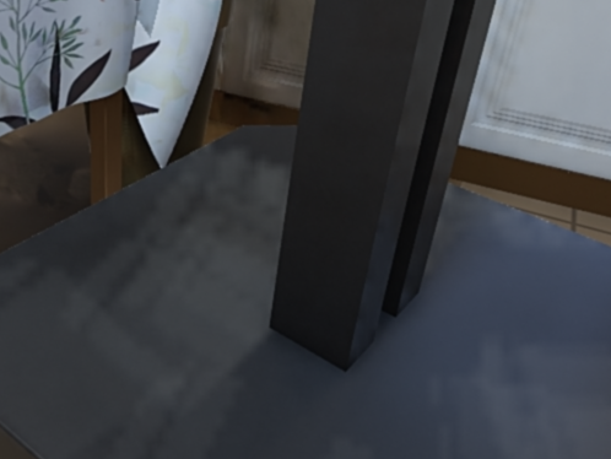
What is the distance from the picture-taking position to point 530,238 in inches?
34.31

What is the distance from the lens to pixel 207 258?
0.755m

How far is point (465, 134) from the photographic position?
4.682 feet

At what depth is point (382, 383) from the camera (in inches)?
25.61

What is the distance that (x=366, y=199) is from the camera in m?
0.564

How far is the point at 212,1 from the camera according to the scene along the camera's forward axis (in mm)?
949

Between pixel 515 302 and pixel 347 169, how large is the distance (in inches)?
11.58

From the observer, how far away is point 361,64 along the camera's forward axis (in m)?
0.516

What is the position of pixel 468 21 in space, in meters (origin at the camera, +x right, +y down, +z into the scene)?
(0.120, -0.157, 0.561)

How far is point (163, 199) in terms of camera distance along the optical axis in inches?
32.78

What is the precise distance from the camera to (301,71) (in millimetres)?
1451

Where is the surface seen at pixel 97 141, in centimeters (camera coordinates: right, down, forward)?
(-31.3, -13.2, 107.1)

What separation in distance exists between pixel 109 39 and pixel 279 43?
0.584m

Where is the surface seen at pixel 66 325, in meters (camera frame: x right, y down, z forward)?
(-0.213, 0.086, 0.644)
